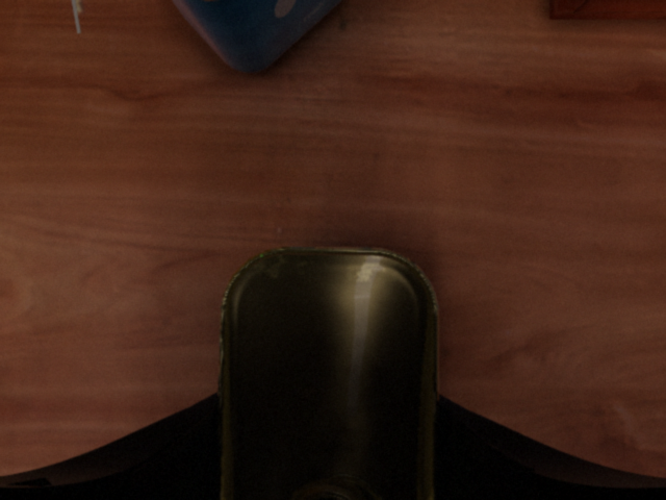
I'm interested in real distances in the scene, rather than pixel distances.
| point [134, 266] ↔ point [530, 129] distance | 17 centimeters |
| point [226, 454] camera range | 9 centimeters |
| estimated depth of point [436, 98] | 14 centimeters |
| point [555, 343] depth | 14 centimeters |
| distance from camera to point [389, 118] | 14 centimeters |
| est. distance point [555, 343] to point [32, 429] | 21 centimeters |
